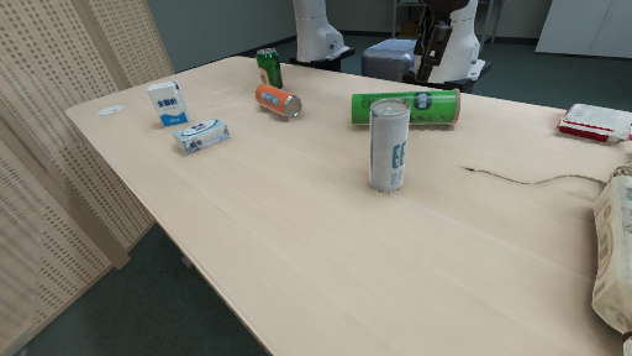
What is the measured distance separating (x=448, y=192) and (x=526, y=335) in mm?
203

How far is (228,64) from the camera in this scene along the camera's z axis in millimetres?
1180

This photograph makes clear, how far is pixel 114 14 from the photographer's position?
1.247 meters

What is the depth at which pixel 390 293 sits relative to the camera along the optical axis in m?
0.299

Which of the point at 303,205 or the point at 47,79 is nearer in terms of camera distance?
the point at 303,205

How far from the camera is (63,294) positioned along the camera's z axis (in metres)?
1.120

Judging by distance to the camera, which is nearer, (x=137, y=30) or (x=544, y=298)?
(x=544, y=298)

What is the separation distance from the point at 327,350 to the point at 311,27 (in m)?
0.984

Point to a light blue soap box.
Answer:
(199, 136)

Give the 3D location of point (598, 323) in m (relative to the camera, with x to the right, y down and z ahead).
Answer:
(0.262, 0.135, 0.256)

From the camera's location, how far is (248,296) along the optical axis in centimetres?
31.5

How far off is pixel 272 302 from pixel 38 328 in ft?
4.408

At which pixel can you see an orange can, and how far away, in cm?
(282,99), 65.4 cm

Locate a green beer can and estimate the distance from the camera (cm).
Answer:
(264, 64), 79.0 cm

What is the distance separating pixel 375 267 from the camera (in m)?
0.327

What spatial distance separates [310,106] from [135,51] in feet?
3.847

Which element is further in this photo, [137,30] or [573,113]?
[137,30]

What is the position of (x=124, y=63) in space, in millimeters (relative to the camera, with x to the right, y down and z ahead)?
(-897, -533, 1286)

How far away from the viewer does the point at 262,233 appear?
0.390m

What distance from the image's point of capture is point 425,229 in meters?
0.364
